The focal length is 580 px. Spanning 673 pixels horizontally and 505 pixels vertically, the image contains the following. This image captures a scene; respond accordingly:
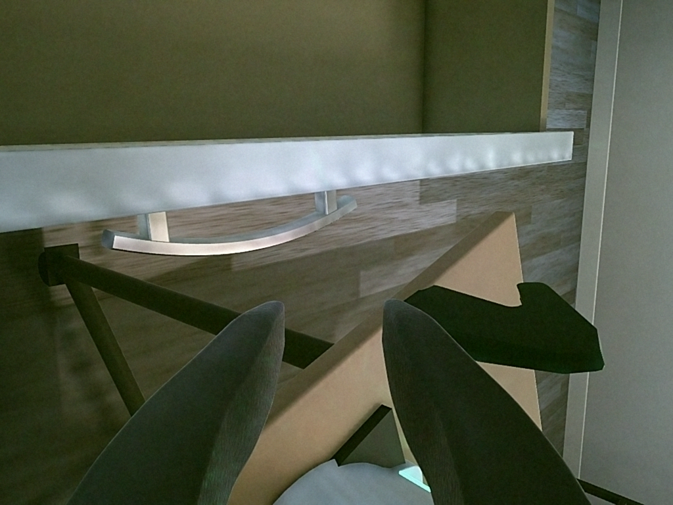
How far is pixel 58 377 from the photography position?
984mm

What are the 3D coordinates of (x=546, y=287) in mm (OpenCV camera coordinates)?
(132, 22, 360)

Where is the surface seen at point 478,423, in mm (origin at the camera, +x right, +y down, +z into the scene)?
(24, 29, 99)

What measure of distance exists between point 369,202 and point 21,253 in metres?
0.867

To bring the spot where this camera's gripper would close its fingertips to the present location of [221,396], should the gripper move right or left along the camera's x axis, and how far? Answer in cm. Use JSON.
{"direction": "left", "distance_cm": 2.0}

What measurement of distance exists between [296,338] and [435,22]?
0.292 meters

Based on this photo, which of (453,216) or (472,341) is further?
(453,216)

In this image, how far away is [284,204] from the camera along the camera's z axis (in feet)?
4.308

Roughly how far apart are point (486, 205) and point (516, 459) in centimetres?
199.2

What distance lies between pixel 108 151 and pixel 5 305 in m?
0.894

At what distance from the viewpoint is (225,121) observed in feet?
0.998

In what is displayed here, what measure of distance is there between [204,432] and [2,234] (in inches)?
36.87

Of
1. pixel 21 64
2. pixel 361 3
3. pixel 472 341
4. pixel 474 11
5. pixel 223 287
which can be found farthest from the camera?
pixel 223 287

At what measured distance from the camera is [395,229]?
1.639 meters

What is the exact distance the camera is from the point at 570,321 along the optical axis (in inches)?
12.20

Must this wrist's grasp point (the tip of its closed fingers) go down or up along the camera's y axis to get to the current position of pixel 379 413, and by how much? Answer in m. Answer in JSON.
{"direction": "down", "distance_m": 0.076}

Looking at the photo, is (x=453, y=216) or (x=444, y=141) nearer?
(x=444, y=141)

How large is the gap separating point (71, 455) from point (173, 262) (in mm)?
385

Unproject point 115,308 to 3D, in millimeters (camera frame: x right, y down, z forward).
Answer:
(-401, 102, 1044)

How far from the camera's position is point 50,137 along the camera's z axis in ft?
0.788

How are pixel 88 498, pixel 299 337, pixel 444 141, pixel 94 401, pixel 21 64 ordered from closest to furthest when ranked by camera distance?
pixel 88 498 < pixel 21 64 < pixel 444 141 < pixel 299 337 < pixel 94 401

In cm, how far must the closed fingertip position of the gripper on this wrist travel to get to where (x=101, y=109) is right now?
16.7

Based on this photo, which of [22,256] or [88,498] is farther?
[22,256]

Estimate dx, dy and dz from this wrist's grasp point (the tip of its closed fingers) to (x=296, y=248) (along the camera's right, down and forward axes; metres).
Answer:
(-0.093, -0.031, 1.206)

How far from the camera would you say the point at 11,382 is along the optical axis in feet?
3.049

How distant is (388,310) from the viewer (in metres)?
0.146

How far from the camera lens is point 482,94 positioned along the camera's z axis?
40.0 centimetres
